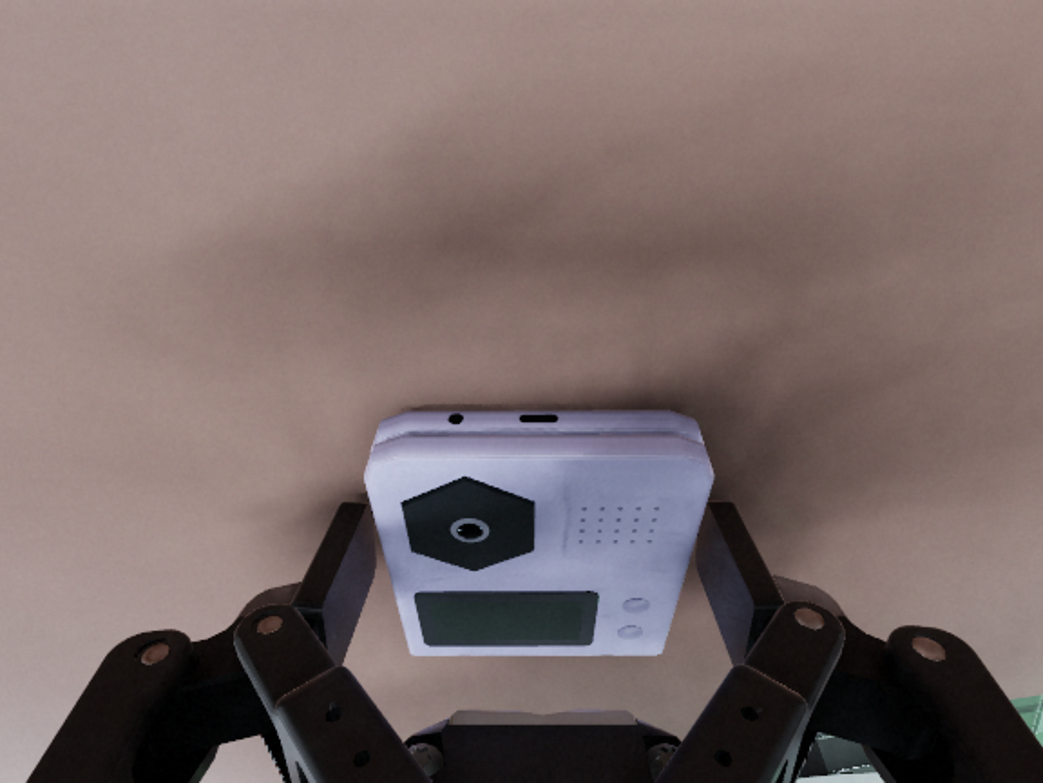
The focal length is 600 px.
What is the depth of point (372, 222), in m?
0.106
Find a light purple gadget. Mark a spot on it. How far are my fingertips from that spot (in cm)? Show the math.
Where the fingertips would meet: at (536, 505), depth ≈ 16.9 cm
Light purple gadget: at (600, 522), depth ≈ 13.4 cm
Ahead = object depth - fingertip depth = 13.4 - 16.9 = -3.5 cm
Right of the fingertips ≈ 1.4 cm
Down from the fingertips ≈ -0.2 cm
Straight-line distance = sqrt(ahead^2 + right^2 + down^2) = sqrt((-3.5)^2 + 1.4^2 + (-0.2)^2) = 3.8 cm
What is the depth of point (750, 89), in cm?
9.2
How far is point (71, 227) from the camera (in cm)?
10.6
